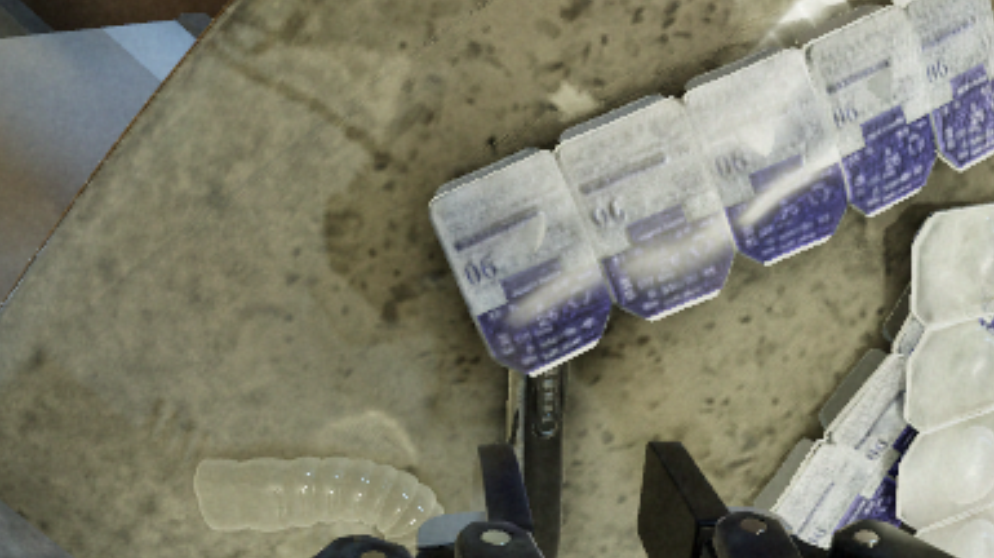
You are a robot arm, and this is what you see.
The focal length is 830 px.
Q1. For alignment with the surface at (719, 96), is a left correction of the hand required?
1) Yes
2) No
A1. 2)

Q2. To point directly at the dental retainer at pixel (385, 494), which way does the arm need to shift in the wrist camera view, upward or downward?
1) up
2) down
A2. 2)

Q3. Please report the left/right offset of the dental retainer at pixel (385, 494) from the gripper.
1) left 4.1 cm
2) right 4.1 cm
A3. 1)

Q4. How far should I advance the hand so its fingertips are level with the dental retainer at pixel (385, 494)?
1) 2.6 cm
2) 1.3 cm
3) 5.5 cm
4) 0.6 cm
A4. 1)

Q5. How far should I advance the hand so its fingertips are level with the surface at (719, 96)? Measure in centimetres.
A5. 1.2 cm

